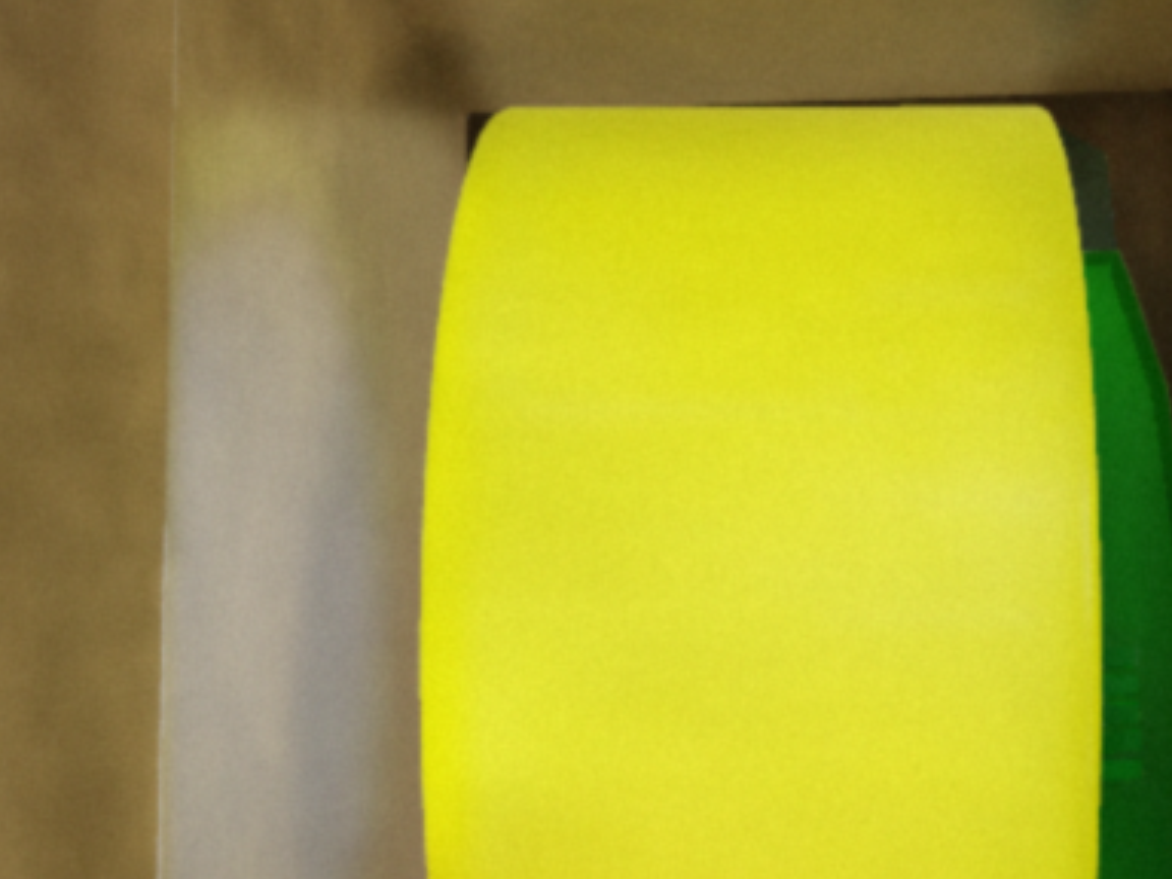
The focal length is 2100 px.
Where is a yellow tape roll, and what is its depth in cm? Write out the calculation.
Pixel: (874, 834)
Opposite edges: (421, 653), (1101, 653)
Span in the image = 1101 - 421 = 680 px
Actual span ≈ 4.6 cm
Depth = focal length · actual span / span in the image = 2100 · 4.6 / 680 = 14.2 cm
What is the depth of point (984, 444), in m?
0.144
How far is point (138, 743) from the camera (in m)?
0.128
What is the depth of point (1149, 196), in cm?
23.3
